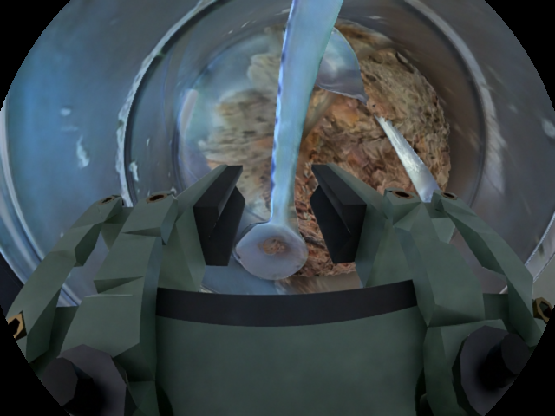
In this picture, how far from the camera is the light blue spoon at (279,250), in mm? 196 mm or so.
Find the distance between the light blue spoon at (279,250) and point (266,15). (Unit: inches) Somewhere around 7.6 in.
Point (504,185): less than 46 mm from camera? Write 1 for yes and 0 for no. 0
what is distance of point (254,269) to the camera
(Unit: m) The camera is 0.197 m from point (254,269).
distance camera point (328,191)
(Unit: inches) Around 2.7 in.
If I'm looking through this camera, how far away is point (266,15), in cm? 7.8 cm or so.
